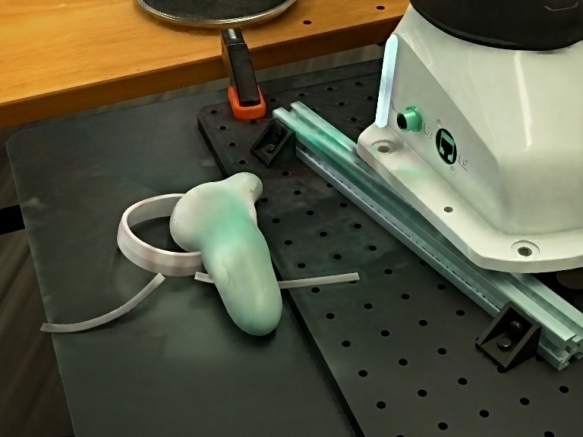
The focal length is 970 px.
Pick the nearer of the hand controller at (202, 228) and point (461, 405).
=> point (461, 405)
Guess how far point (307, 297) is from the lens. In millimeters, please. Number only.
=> 614
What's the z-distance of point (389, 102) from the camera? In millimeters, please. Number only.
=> 662
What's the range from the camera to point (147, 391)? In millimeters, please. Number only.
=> 571
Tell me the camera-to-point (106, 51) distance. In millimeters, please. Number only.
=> 894
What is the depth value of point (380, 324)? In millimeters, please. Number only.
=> 594
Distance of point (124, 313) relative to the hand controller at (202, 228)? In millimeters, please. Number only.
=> 74
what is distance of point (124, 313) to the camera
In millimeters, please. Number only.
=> 611
